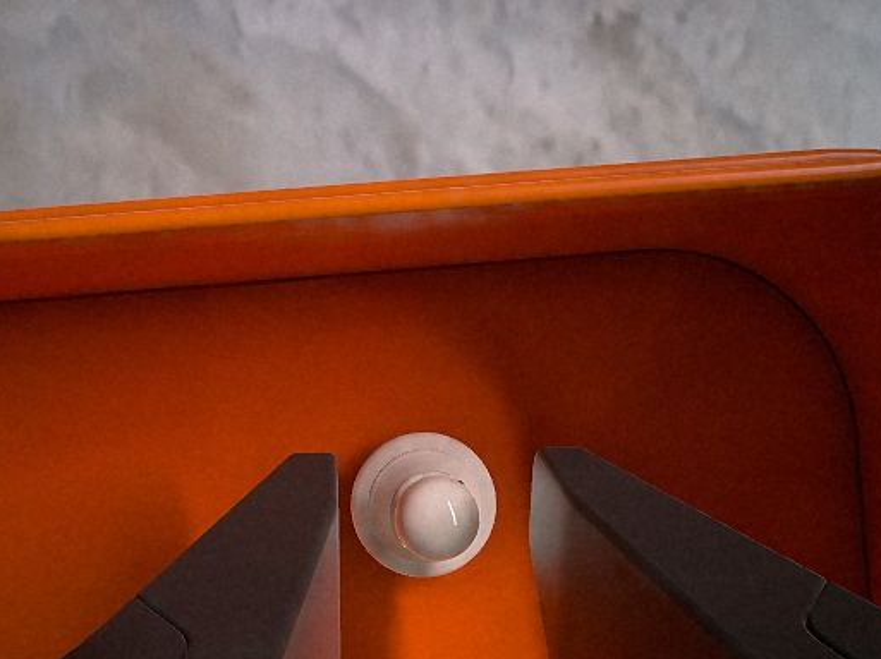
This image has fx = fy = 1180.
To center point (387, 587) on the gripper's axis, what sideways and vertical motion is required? 0.3 centimeters left, 2.1 centimeters down
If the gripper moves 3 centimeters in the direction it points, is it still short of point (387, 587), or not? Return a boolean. false
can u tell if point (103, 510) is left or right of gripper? left
